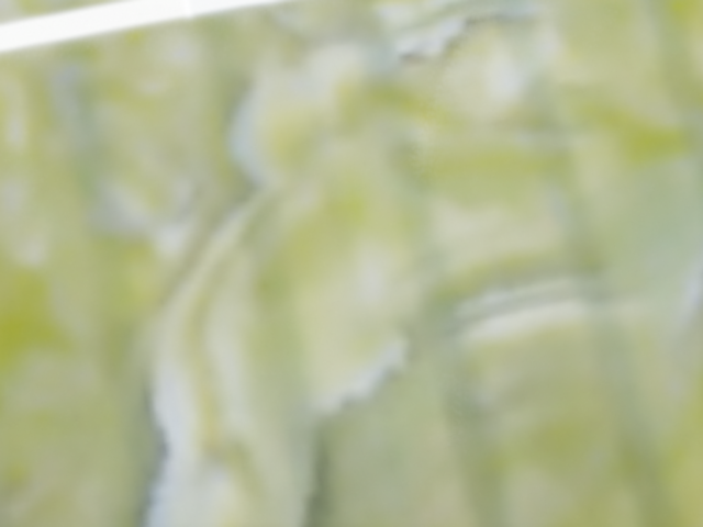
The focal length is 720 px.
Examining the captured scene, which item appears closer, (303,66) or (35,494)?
(35,494)

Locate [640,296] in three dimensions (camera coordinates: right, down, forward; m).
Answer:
(0.075, 0.009, 0.185)

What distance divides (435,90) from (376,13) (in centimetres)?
2.8

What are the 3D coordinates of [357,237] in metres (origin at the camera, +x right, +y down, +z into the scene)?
(0.002, -0.007, 0.187)

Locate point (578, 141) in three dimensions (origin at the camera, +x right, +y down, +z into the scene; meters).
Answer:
(0.061, -0.033, 0.192)

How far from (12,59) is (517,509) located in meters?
0.18

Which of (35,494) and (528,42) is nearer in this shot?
(35,494)

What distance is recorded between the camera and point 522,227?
0.617ft

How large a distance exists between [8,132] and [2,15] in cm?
3.4

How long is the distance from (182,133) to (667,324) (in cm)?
13.6

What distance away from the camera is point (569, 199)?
0.19 meters

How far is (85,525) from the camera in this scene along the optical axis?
174mm

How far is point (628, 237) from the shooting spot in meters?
0.19

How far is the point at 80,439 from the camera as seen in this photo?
0.582ft

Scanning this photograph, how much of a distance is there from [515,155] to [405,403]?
7.2cm

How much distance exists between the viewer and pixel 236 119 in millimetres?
192

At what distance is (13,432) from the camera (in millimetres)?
177

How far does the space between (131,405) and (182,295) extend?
0.099ft

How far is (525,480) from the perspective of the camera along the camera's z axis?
177 millimetres

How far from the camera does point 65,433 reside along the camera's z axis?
17.8 cm
